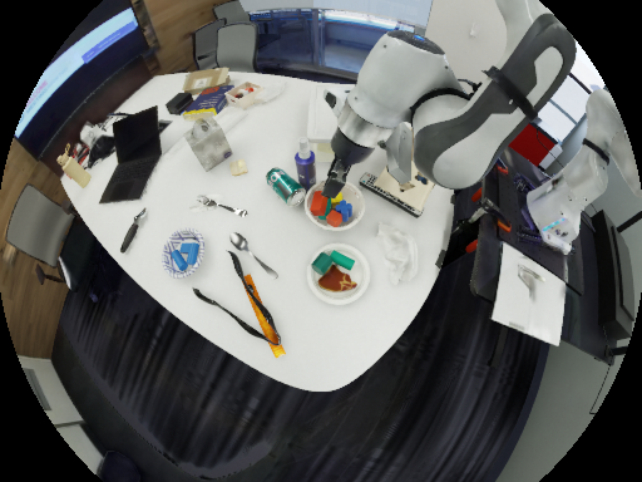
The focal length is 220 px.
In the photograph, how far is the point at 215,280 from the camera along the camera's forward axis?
54.5cm

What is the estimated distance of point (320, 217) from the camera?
0.588m

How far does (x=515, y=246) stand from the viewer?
398 millimetres

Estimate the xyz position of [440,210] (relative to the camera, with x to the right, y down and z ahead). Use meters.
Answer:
(0.367, -0.094, 0.614)

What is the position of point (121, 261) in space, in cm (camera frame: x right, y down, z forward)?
(-70.7, 7.3, 56.6)

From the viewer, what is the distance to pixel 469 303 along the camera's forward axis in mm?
1207

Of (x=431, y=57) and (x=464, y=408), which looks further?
(x=464, y=408)

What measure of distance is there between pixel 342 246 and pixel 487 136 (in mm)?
428

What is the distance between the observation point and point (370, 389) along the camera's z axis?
3.425ft

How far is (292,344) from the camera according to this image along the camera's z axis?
484mm

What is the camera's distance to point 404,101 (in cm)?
22.4

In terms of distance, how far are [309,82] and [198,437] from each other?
216.5cm

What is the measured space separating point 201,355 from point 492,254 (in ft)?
4.903

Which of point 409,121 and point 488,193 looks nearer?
point 409,121

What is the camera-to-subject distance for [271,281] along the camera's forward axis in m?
0.543

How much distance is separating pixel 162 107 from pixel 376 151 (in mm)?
1260

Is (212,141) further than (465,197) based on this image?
No
